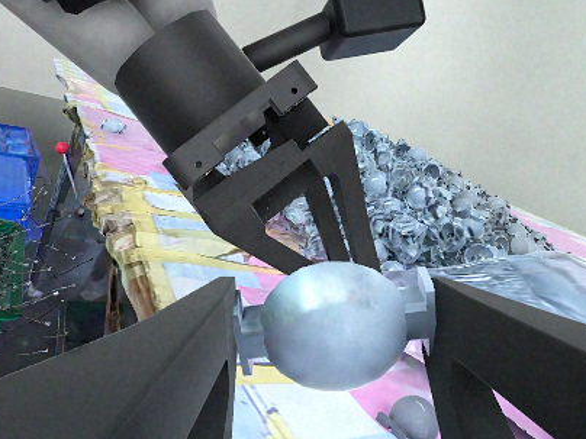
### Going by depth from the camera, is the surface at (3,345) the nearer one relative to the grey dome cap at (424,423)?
No

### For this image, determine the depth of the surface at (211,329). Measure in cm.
6.1 cm

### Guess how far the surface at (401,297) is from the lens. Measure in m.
0.083 m

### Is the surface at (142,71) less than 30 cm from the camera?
Yes

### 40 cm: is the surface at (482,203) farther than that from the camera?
Yes

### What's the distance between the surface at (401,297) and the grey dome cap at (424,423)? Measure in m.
0.188 m

